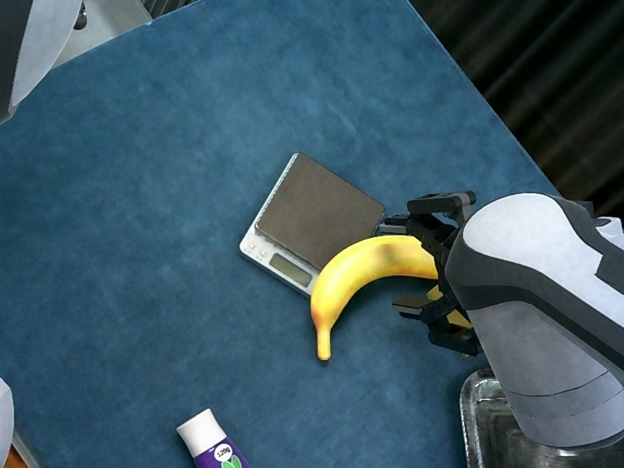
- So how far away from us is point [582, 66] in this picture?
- 130.2cm
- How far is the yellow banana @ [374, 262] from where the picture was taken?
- 110.0cm
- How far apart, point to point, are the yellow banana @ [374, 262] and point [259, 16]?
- 29.5cm
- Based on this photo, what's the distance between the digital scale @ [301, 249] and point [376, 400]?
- 15.1cm
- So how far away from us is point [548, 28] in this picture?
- 131.0cm
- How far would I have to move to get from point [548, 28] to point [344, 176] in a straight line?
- 30.1cm
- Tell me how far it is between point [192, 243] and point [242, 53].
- 21.6cm
